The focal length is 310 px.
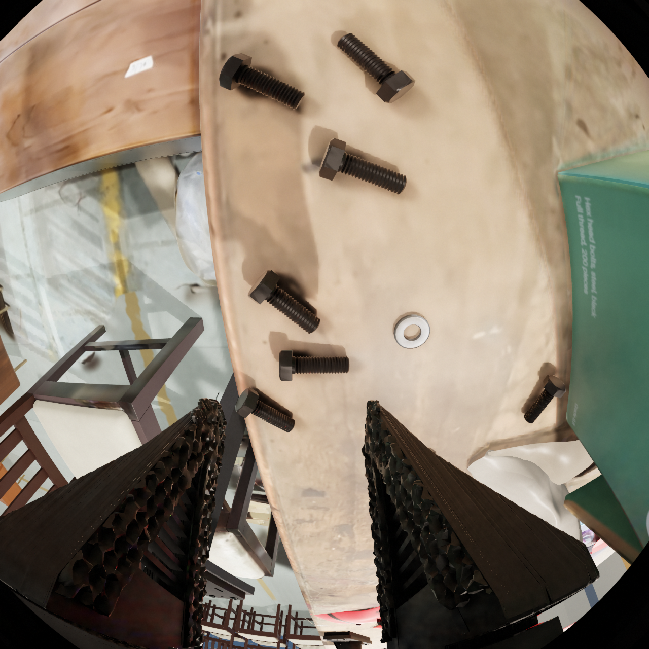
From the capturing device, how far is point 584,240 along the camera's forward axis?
0.324 feet

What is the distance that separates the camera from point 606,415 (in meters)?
0.11

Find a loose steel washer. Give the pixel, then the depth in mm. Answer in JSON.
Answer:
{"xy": [407, 344], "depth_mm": 136}

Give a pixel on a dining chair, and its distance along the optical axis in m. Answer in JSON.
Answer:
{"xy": [100, 415], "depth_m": 0.575}

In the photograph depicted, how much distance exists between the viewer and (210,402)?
0.285 feet

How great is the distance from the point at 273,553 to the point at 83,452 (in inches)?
34.30

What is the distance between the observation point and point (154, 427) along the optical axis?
0.66 metres

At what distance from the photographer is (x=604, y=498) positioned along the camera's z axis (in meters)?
0.14

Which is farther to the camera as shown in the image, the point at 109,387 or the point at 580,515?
the point at 109,387

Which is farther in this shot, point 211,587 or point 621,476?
point 211,587

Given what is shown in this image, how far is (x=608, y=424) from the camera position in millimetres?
109

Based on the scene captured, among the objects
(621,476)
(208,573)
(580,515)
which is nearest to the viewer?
(621,476)

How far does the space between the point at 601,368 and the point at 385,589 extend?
13.7 centimetres

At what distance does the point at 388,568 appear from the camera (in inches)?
2.51

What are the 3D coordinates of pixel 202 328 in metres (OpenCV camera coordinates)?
(-0.397, 0.014, 0.974)

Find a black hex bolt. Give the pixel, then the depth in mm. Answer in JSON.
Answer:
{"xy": [310, 364], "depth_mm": 134}

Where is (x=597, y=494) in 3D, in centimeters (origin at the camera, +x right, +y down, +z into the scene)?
(21.5, 13.4, 15.5)

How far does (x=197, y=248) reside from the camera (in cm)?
69.6

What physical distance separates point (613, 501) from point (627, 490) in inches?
3.41

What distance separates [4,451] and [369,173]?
1031mm
